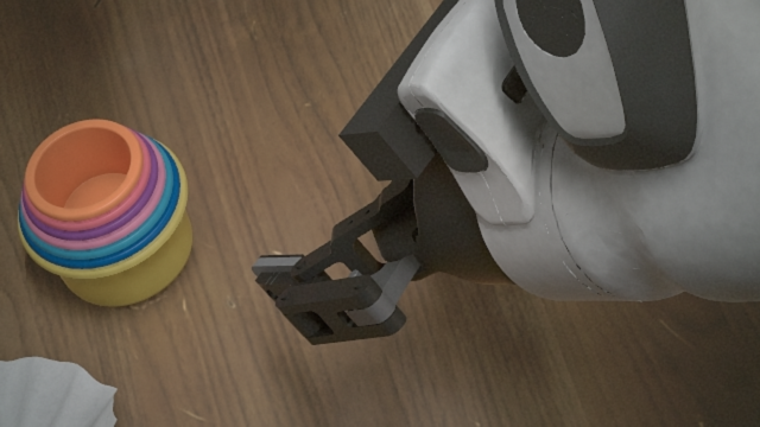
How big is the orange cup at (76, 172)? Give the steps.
Actual size ≈ 5.9 cm
Edges: (28, 197), (138, 142)
Apparent size = √((138 − 28)² + (197 − 142)²) = 123 px
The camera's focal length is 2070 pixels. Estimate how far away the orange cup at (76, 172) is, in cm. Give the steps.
Depth = focal length × actual size ÷ apparent size = 2070 × 5.9 ÷ 123 = 99.3 cm
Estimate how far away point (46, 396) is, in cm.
99.0
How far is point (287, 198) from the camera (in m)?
1.060
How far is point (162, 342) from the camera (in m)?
1.025
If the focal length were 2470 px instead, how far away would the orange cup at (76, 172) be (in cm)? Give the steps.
Depth = focal length × actual size ÷ apparent size = 2470 × 5.9 ÷ 123 = 118.5 cm
